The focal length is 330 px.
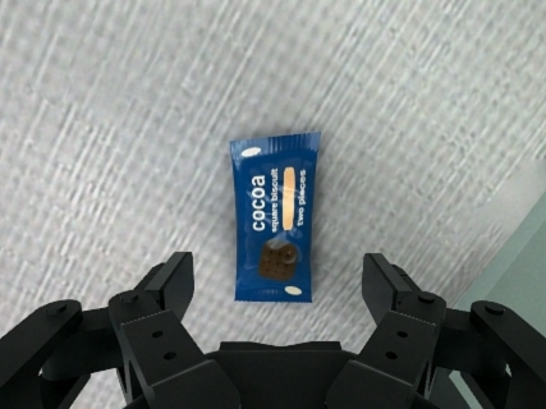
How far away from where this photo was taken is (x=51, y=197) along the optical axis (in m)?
0.224

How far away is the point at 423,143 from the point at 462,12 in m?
0.081

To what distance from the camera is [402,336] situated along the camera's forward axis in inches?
3.08

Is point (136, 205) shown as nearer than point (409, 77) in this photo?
No

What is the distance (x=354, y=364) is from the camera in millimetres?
64

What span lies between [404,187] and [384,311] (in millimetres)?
125

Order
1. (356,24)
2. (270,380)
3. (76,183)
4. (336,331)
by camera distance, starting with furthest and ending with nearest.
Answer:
(336,331) → (76,183) → (356,24) → (270,380)

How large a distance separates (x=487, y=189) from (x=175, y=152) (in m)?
0.213

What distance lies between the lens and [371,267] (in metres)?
0.135

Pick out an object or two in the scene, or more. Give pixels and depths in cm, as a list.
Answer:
- blue snack packet (278,229): 21.1 cm

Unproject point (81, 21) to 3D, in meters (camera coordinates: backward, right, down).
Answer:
(-0.199, -0.113, -0.108)

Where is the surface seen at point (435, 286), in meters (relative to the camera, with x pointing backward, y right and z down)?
(-0.238, 0.121, 0.061)

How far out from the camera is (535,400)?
7.1 centimetres

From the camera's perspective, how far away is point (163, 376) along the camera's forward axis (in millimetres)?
65

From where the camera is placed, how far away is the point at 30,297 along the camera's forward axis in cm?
24.1

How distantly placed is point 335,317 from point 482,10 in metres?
0.225

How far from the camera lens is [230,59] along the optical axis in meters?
0.203

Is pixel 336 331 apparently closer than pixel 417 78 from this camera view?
No
